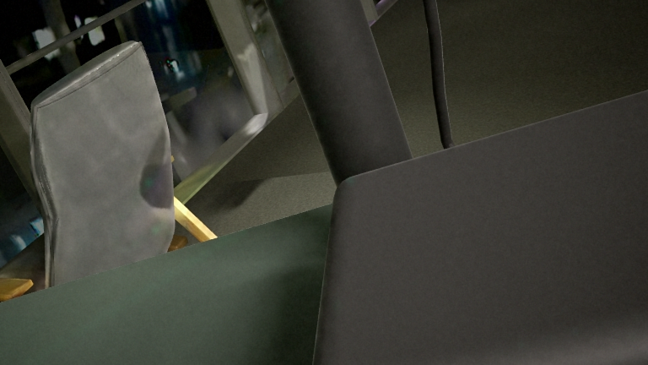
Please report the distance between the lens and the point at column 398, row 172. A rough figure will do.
23 centimetres
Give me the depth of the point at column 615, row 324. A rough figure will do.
13 centimetres
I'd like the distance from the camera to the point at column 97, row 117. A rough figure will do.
179 centimetres
